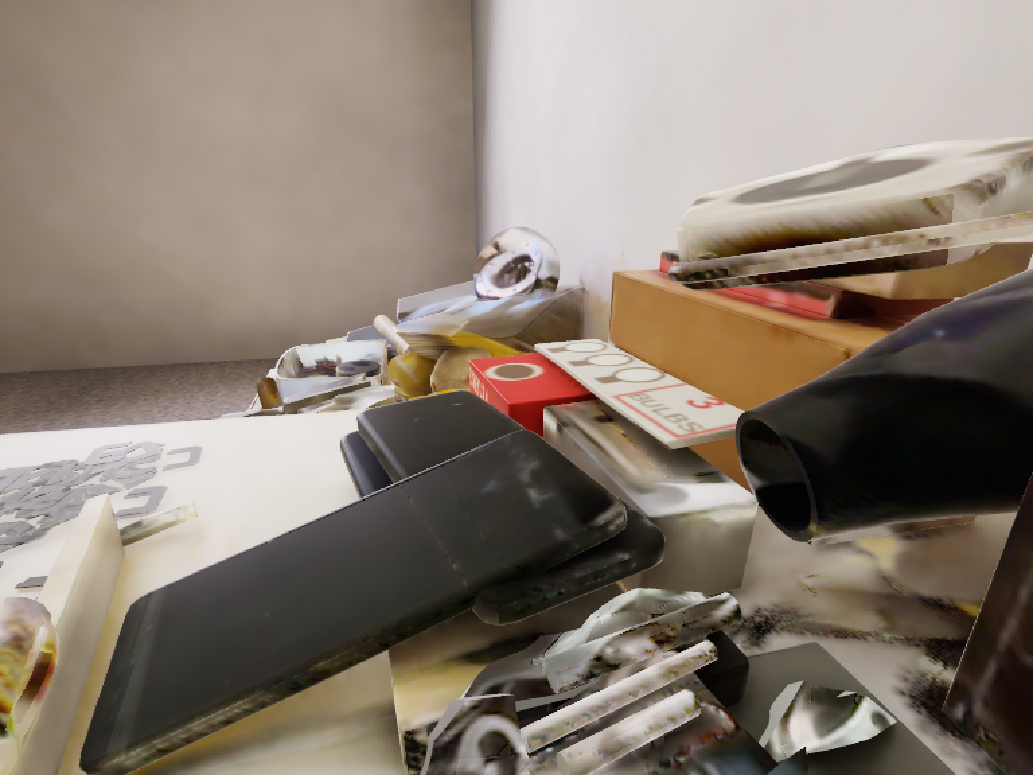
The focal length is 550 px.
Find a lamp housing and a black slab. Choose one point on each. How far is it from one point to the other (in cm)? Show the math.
Lamp housing: at (498, 292), depth ~ 104.2 cm
Black slab: at (268, 608), depth ~ 17.8 cm
Gap in the image plane ~ 25.7 cm
Depth gap = 104.2 - 17.8 = 86.4 cm
Straight-line distance = sqrt(gap in the image plane**2 + depth gap**2) = sqrt(25.7**2 + 86.4**2) = 90.1 cm
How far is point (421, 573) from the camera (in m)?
0.172
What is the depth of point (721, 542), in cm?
20.9
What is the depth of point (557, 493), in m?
0.188
